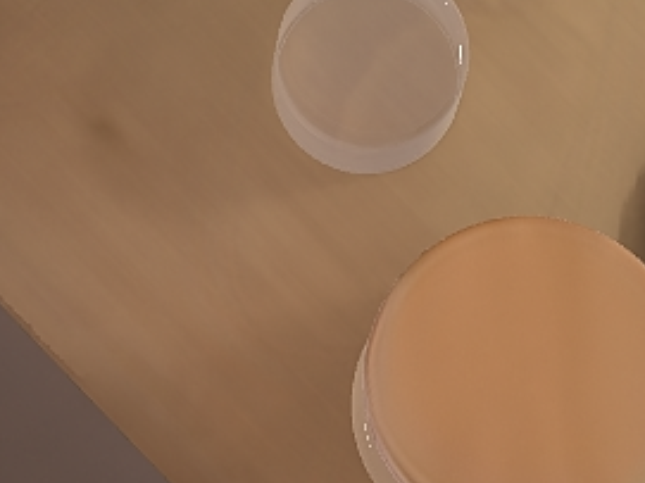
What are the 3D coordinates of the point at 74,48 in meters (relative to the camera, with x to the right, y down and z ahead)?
(-0.088, -0.068, 1.281)

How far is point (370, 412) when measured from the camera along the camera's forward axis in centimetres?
111.3

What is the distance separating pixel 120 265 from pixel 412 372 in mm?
191

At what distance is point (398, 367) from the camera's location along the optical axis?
3.655ft

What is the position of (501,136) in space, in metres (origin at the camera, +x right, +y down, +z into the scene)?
(0.063, -0.037, 1.282)

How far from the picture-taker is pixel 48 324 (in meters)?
1.271

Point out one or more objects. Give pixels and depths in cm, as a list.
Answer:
- clear cup (401, 39): 121.7 cm

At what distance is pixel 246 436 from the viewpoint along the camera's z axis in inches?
49.96

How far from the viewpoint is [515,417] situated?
111.3 centimetres

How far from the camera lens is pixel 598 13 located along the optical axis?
4.223 ft

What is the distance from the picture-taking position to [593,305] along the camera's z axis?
43.98 inches

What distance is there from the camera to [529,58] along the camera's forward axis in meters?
1.285

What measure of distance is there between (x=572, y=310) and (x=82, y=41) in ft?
0.817
